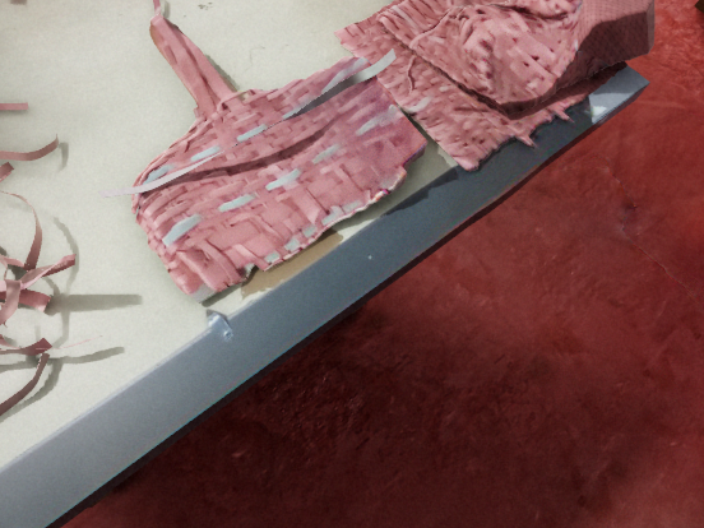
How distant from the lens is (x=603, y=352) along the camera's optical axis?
3.026 ft

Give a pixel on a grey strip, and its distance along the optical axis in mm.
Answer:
(316, 101), 354 mm

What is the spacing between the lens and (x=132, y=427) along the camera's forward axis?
292 mm

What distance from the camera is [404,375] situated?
86.5 centimetres

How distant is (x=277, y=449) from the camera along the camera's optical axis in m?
0.794

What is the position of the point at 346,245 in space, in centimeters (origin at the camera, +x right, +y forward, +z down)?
(-0.4, 35.9, -1.4)

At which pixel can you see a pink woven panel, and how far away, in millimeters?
(240, 193), 347 millimeters

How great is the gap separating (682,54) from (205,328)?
1.541m

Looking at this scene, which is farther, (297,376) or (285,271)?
(297,376)

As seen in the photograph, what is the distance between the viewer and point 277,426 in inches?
31.83

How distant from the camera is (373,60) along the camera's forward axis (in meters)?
0.440

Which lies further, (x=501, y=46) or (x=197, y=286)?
(x=501, y=46)

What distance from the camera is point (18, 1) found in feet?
1.418

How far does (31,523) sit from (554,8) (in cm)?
51.8

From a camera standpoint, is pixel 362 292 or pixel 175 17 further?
pixel 175 17

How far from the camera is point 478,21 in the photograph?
421 mm

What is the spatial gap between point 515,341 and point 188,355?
0.729 m

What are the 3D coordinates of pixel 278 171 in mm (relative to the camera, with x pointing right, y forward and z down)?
(-53, 359, -67)

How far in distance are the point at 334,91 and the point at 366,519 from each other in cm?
65.7
